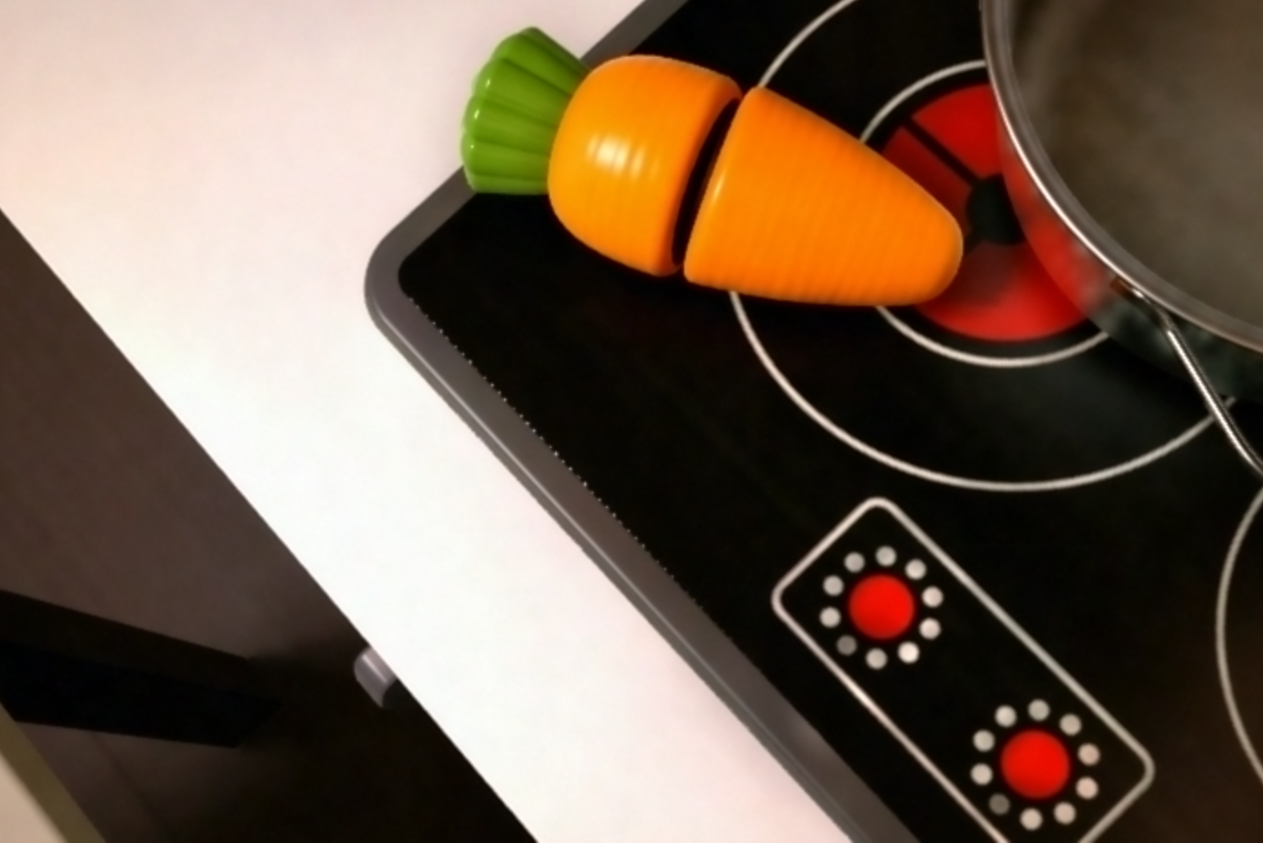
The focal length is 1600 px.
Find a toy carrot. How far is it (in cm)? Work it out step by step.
Location: (792, 193)
Edge pixels: (784, 300), (862, 143)
Apparent size = √((862 - 784)² + (300 - 143)²) = 175 px
True size ≈ 3.0 cm
Depth = focal length × true size / apparent size = 1600 × 3.0 / 175 = 27.4 cm
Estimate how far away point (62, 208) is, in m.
0.33
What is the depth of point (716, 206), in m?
0.27
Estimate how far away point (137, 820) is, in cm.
86.5
